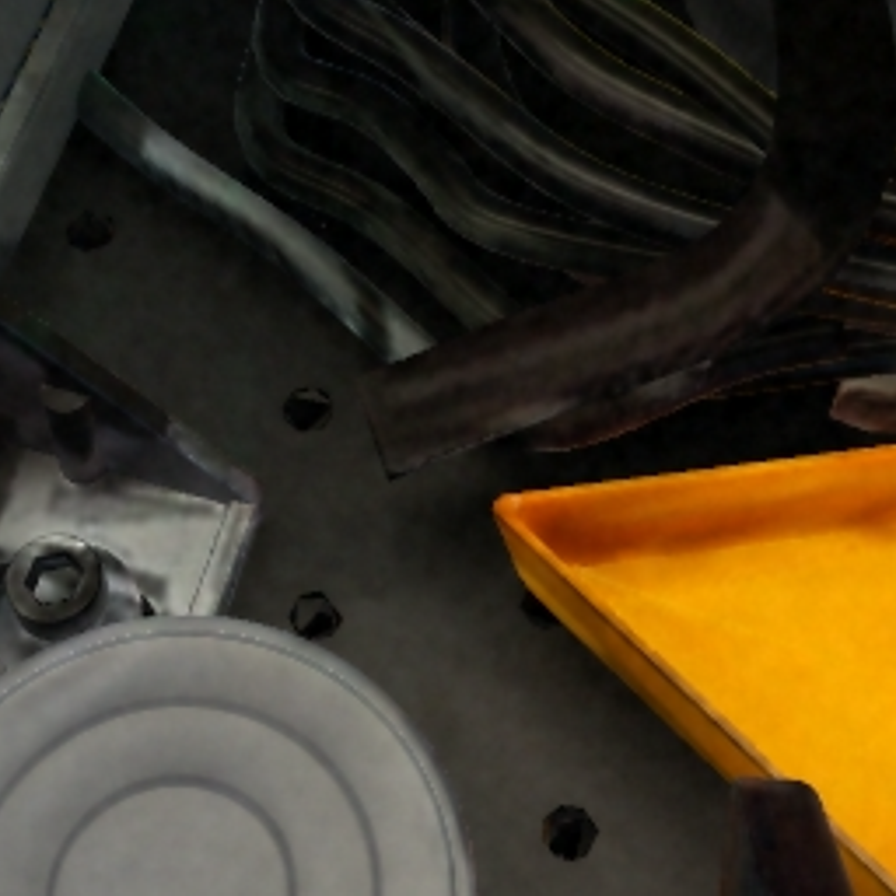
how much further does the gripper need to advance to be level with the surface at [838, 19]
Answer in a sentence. The surface at [838, 19] is 64 mm ahead.
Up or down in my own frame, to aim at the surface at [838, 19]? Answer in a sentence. That's a move up.
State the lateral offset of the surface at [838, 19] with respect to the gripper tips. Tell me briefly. Around 53 mm to the right.
